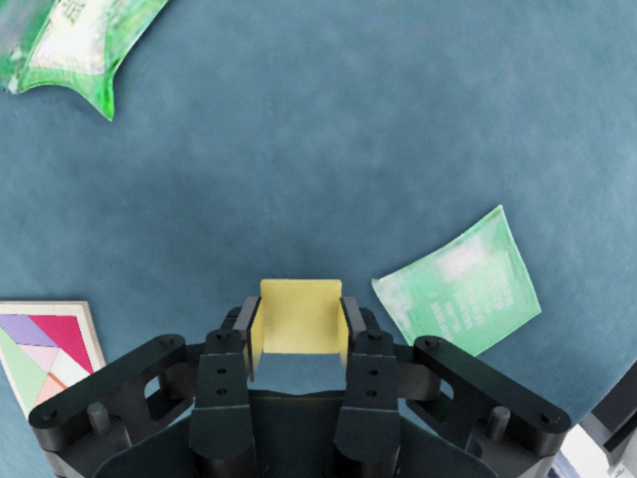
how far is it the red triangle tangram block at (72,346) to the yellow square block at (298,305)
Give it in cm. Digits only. 17.7
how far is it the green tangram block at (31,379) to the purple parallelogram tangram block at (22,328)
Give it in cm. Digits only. 4.9
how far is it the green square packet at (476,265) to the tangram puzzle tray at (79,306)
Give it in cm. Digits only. 25.5
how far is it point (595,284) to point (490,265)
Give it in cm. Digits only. 11.0
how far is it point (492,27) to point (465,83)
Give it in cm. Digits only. 4.6
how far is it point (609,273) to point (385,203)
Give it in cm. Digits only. 19.8
